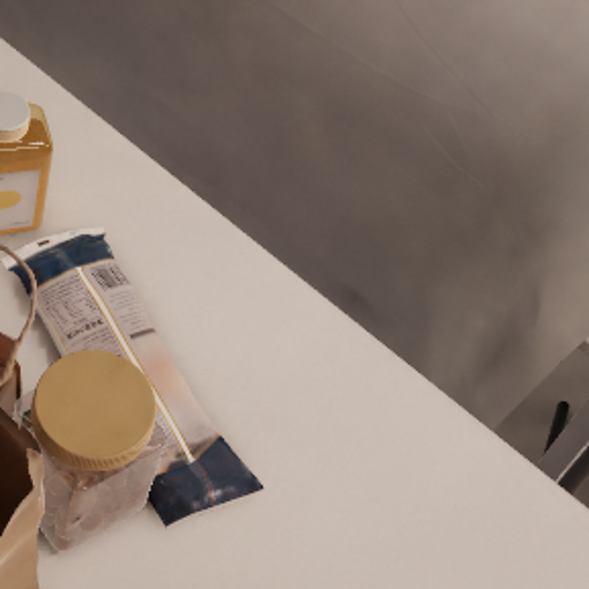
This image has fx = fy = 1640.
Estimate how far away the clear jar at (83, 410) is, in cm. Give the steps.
Physical size ≈ 9.5 cm
Opposite edges: (30, 410), (156, 410)
Size in the image = 156 - 30 = 126 px
Depth = focal length · physical size / size in the image = 1640 · 9.5 / 126 = 123.7 cm
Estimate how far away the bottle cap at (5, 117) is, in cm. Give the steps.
Physical size ≈ 4.3 cm
Opposite edges: (5, 92), (5, 142)
Size in the image = 142 - 92 = 50 px
Depth = focal length · physical size / size in the image = 1640 · 4.3 / 50 = 141.0 cm
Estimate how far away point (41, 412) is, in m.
1.222
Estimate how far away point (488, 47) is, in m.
1.637
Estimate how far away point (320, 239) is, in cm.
204.4
